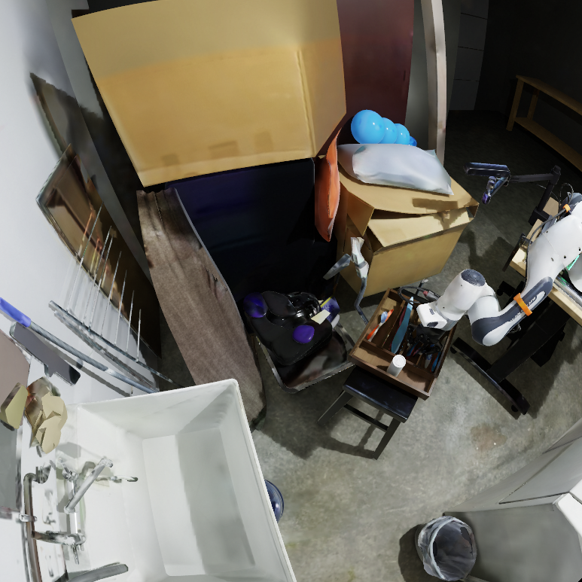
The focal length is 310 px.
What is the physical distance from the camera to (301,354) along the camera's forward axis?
1.353 meters

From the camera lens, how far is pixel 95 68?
60.1 cm

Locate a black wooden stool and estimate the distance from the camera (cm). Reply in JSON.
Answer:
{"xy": [360, 388], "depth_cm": 92.8}

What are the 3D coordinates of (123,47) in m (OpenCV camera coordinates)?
(-0.455, -0.666, 0.583)

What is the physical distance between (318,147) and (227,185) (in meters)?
0.348

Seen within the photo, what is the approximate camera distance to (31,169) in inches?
28.79

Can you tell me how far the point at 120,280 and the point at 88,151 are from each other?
69.1 cm

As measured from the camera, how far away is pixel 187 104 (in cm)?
77.0

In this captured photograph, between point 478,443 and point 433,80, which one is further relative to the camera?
point 478,443

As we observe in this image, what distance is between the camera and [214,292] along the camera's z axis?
1235 millimetres

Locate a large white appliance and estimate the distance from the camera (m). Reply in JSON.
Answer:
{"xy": [529, 486], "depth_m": 0.796}

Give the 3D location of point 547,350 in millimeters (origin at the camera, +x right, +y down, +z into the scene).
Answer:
(1443, 380, 1336)

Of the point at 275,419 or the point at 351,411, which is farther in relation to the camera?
the point at 275,419

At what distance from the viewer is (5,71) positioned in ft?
1.669

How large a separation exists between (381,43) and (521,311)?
44.60 inches

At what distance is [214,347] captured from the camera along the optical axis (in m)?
1.315

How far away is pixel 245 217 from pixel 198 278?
0.292 m

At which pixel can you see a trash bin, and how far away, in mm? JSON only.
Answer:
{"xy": [446, 550], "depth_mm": 1002}

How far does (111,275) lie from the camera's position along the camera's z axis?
128.5cm

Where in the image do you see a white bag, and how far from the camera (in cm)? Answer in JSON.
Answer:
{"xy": [370, 167], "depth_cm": 113.7}
